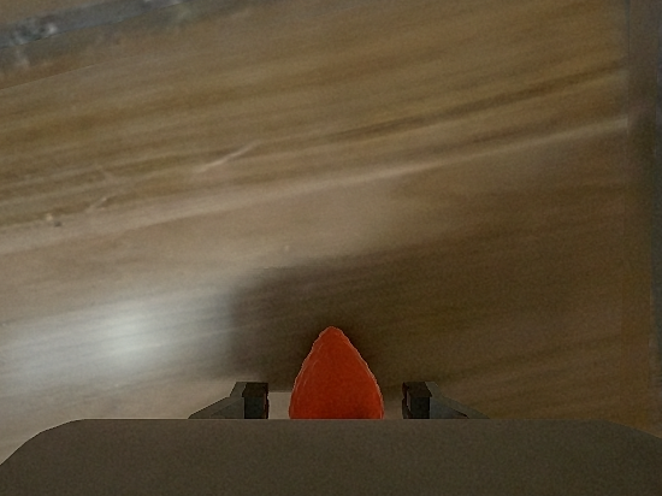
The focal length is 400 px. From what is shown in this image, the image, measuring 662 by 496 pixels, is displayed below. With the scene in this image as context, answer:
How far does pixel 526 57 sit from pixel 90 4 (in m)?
0.20

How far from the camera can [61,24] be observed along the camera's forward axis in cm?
17.5

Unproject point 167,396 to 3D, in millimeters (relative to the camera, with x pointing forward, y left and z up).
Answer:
(198, 82, -75)

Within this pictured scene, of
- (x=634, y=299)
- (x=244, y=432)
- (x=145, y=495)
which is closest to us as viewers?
(x=145, y=495)

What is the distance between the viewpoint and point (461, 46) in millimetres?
181

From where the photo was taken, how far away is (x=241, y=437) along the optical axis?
12.4 centimetres

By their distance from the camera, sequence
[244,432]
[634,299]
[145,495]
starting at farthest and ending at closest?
[634,299] > [244,432] > [145,495]

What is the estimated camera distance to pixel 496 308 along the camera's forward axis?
0.20m

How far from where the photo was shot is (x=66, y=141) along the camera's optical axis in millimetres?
182

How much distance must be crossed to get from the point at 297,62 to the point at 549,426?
17.3 centimetres

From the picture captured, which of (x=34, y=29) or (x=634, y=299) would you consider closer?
(x=34, y=29)

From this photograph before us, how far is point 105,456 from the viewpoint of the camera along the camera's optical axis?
114mm

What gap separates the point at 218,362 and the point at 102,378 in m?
0.06

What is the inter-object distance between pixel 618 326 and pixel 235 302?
188mm

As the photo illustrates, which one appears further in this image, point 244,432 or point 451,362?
point 451,362

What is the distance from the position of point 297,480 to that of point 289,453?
1.2cm

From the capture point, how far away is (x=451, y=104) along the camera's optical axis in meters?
0.18

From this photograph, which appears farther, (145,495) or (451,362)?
(451,362)

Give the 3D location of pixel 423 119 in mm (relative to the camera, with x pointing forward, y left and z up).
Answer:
(184, -42, 59)

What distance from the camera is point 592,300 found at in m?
0.20

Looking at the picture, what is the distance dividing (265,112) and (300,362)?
121 millimetres

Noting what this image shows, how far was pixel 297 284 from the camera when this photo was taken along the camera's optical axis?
192 millimetres

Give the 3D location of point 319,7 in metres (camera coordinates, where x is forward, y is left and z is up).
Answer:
(0.177, 0.005, 0.106)
